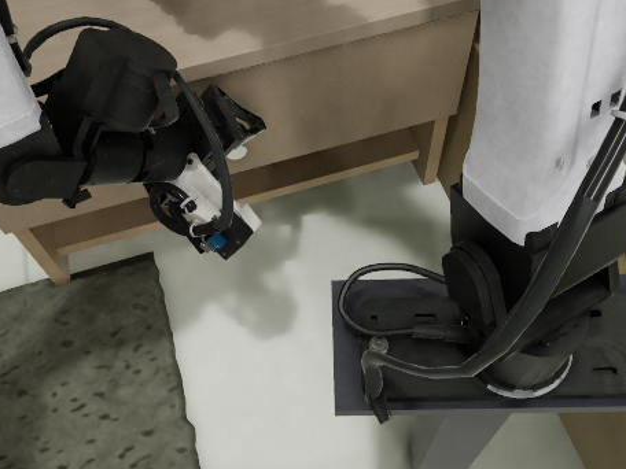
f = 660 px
- Tell me the distance between the camera and the point at (x=36, y=353). Give it in centimeters.
= 81.6
- Looking from the camera, how much further away is the point at (x=220, y=198) than the point at (x=494, y=406)? Give it in centimeters.
= 17.1
- Give me the range from the camera to the point at (x=260, y=3). Give it in centimeters.
= 64.2
- Roughly how far is the point at (x=220, y=198) from the point at (x=494, y=406) in the actual scene? Give it in centimeters.
= 30.0
- How far is the point at (x=140, y=185) from where the picture was taken? Give it in centimeters.
= 72.6
- how far between the point at (x=36, y=353) and the point at (x=390, y=421)
Give it in centimeters.
= 44.2
- So how far away from us is the point at (x=596, y=139) in this picture? Give it in centimeters.
= 27.7
